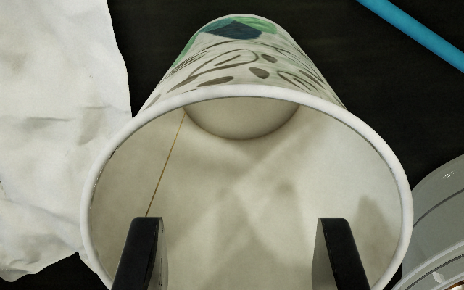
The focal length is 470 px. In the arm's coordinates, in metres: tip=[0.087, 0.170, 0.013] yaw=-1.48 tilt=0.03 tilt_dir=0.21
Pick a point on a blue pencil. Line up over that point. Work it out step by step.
Blue pencil: at (400, 18)
Going straight down, the gripper lands at: (236, 73)
Gap right in the image ≈ 0.071 m
Gap up in the image ≈ 0.025 m
Image right, in the arm's axes = (cos(yaw), sin(yaw)) = (cos(-1.48), sin(-1.48)) = (0.091, -0.996)
Image up, in the arm's axes = (-sin(yaw), cos(yaw)) = (0.996, 0.091)
Move = gap right × image right + gap up × image up = 0.071 × (0.091, -0.996) + 0.025 × (0.996, 0.091) = (0.031, -0.068) m
Target = tip + move = (0.087, 0.170) + (0.031, -0.068) = (0.118, 0.102) m
Distance to move = √(0.031² + (-0.068)²) = 0.075 m
Lined up to begin with (within 0.02 m)? 0.075 ≥ 0.02, so no
